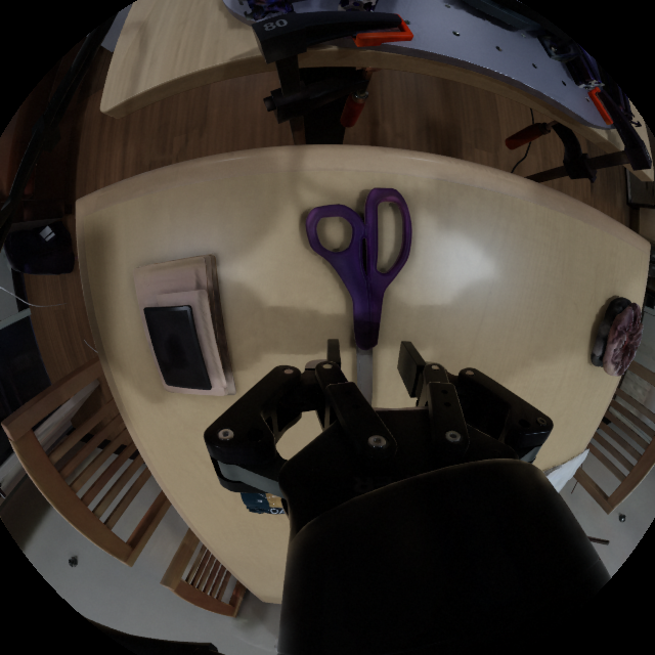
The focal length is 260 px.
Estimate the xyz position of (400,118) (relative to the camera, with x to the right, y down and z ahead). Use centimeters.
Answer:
(27.5, -78.6, 73.2)

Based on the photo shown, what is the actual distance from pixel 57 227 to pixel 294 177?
62.98 inches

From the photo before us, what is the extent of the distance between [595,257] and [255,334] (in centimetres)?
35.8

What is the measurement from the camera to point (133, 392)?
0.221 metres

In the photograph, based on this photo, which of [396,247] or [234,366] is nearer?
[396,247]

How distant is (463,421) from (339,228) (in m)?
0.143

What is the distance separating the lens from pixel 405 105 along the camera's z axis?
711 millimetres

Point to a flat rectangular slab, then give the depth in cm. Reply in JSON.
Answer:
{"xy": [191, 318], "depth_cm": 17.6}

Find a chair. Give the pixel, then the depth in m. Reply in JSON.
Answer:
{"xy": [56, 391], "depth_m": 0.274}

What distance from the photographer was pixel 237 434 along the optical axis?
7.7 cm

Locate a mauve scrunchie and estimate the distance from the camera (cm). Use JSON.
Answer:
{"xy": [612, 365], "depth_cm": 17.7}

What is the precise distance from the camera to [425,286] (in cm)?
18.5

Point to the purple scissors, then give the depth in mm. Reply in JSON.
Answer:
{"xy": [374, 289], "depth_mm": 176}

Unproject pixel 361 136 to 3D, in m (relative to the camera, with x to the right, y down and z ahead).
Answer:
(0.124, -0.692, 0.766)

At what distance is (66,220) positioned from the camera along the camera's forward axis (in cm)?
80.5

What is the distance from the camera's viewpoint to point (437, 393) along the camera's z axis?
96mm

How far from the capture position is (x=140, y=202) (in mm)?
158

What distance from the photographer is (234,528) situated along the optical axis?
0.313 metres

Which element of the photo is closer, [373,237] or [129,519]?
[373,237]

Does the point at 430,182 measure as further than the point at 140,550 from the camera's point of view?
No

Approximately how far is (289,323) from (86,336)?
1576mm
